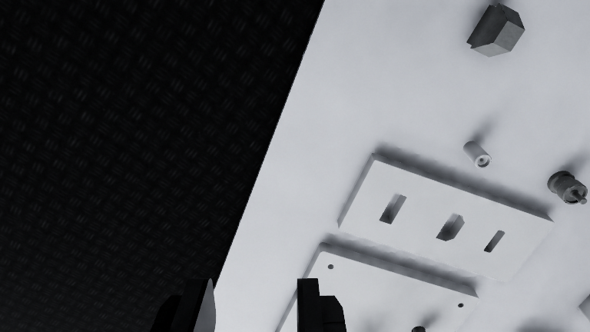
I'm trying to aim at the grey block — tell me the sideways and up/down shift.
9.6 centimetres to the right and 7.3 centimetres up

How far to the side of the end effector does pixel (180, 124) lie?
4.8 centimetres to the left

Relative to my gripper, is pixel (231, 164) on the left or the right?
Left

